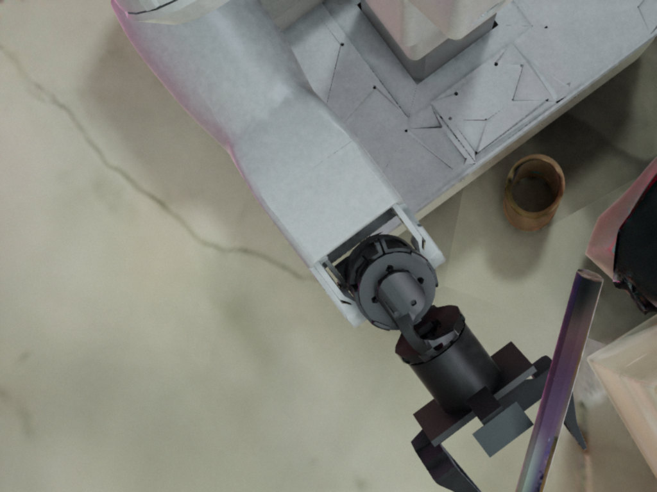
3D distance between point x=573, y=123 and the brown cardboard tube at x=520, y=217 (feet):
0.6
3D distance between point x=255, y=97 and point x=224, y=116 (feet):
0.1
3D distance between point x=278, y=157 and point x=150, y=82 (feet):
3.5
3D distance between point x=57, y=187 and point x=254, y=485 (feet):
1.6
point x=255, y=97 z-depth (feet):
4.7
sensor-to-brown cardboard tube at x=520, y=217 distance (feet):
7.6
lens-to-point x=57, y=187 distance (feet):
8.1
